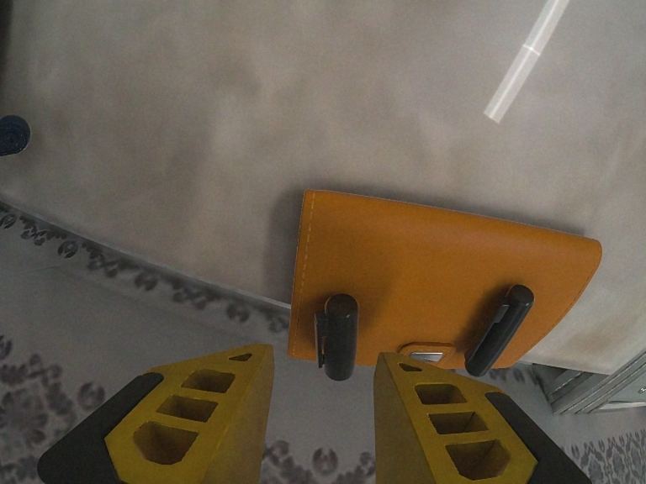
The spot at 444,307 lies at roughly 10.1cm from the camera.
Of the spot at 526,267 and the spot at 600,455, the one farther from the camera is the spot at 600,455.
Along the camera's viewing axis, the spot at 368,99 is 7.7cm out.
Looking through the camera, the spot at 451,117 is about 7.8cm away.
